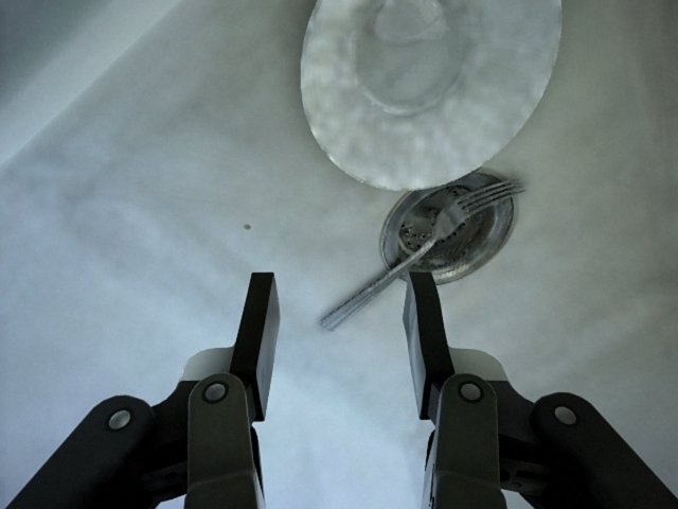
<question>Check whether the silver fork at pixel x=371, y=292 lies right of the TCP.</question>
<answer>Yes</answer>
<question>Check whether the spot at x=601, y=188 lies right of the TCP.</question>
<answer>Yes</answer>
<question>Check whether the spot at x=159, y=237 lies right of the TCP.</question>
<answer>No</answer>
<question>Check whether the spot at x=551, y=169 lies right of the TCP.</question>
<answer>Yes</answer>
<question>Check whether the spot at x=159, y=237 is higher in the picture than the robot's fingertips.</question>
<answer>Yes</answer>
